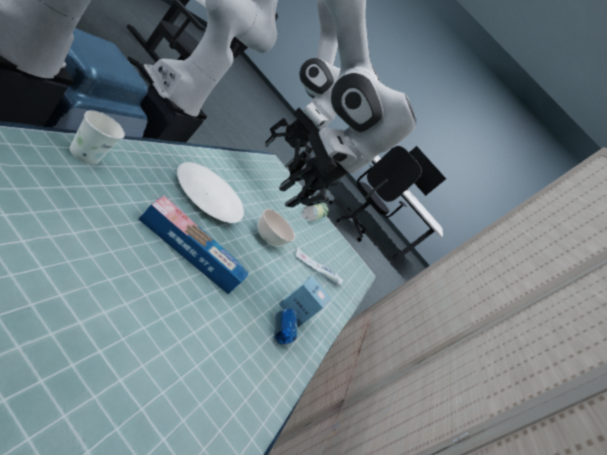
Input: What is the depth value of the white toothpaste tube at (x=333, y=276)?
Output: 115.7 cm
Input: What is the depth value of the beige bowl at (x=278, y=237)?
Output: 99.3 cm
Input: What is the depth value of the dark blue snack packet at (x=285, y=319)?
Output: 79.9 cm
